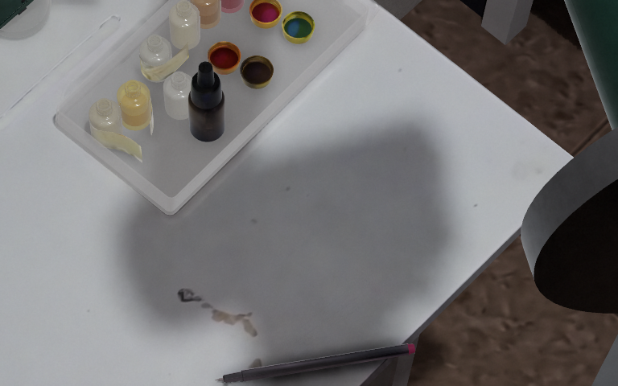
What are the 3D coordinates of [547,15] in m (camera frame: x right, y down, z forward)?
(0.328, -0.244, 2.413)

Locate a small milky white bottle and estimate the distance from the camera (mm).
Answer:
(189, 27), 1385 mm

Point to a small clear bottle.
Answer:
(159, 51)

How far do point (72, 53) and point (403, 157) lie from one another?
0.280 meters

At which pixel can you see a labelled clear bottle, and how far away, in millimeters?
(106, 122), 1341 millimeters

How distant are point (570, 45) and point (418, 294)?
3.718 ft

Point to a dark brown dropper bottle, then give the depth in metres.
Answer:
[199,129], 1.359 metres

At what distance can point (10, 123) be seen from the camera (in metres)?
1.382

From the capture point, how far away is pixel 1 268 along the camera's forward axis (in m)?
1.326

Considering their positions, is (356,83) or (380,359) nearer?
(380,359)

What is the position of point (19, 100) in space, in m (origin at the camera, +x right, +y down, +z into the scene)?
(-0.230, -0.074, 1.392)

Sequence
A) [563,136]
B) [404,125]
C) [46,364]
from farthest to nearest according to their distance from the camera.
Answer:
[563,136], [404,125], [46,364]

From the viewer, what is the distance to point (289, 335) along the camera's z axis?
1.310 m

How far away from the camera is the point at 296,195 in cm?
136.3

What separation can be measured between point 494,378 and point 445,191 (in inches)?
33.11

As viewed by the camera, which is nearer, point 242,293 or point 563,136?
point 242,293

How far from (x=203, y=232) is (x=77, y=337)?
12.6 cm

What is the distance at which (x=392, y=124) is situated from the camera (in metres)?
1.395

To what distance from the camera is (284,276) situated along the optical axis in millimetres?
1331

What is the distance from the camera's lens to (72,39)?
1.419 m

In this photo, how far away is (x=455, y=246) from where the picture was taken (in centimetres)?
134.8

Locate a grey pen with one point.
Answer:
(326, 360)
